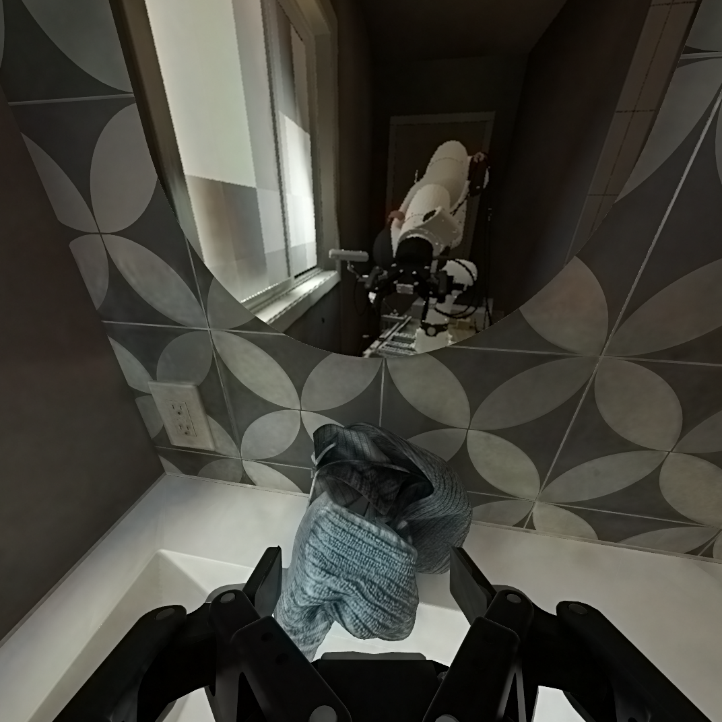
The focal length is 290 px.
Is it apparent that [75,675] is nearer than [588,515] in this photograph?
Yes

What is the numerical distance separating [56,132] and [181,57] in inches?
6.82

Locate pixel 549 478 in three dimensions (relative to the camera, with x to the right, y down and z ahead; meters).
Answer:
(0.250, 0.160, 0.383)

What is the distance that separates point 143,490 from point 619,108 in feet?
2.375

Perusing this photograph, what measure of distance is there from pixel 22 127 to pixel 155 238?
0.156 metres

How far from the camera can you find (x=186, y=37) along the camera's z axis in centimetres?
22.9

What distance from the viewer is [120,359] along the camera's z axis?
1.333 feet

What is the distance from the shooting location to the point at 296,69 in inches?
9.00

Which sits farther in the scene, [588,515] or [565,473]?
[588,515]

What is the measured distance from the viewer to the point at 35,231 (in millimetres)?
308

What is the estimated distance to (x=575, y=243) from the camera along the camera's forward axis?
0.826 feet

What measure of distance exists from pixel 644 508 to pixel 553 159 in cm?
44.3

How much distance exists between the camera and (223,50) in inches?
9.04

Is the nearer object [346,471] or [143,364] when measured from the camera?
[346,471]

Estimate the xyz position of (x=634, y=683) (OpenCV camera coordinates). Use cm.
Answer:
(6.6, 7.9, 6.9)

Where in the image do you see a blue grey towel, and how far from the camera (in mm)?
(371, 570), 215 mm

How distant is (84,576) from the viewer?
35.2 cm

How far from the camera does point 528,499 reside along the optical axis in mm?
404
